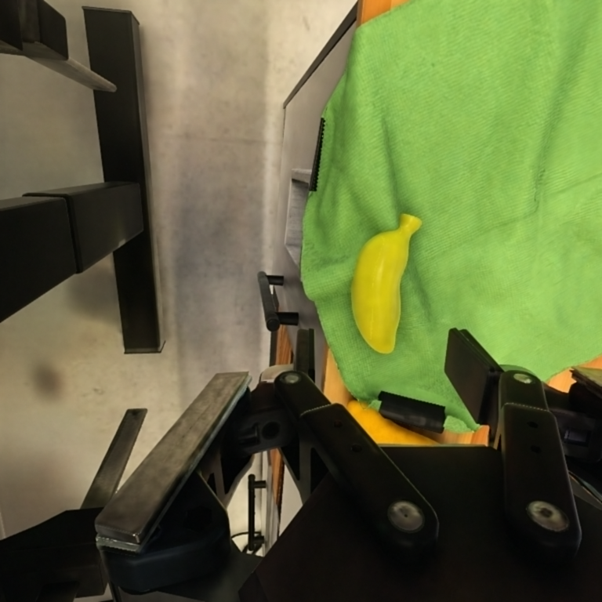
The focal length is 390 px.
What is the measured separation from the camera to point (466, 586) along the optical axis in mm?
65

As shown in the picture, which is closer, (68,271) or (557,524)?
(557,524)

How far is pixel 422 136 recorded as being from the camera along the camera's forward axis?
24.2cm

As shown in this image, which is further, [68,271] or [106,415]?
[106,415]

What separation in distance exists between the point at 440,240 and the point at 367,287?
0.070m

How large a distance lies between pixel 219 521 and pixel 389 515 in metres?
0.032

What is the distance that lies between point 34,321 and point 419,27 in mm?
882

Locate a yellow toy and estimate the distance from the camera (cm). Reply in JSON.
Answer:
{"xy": [383, 296], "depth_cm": 23.8}

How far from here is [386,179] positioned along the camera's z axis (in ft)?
0.773

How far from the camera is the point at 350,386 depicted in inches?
11.50

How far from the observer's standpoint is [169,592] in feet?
0.232

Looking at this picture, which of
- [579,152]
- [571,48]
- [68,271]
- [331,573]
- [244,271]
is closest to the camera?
[331,573]

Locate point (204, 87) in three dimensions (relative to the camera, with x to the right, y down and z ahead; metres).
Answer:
(-0.180, -0.397, 0.719)

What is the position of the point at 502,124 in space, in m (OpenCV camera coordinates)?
(0.129, -0.113, 0.247)

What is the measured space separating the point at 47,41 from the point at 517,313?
31.4cm

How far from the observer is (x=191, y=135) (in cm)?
74.2

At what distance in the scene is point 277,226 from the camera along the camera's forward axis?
0.726 m

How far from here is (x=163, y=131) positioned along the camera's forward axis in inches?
28.84
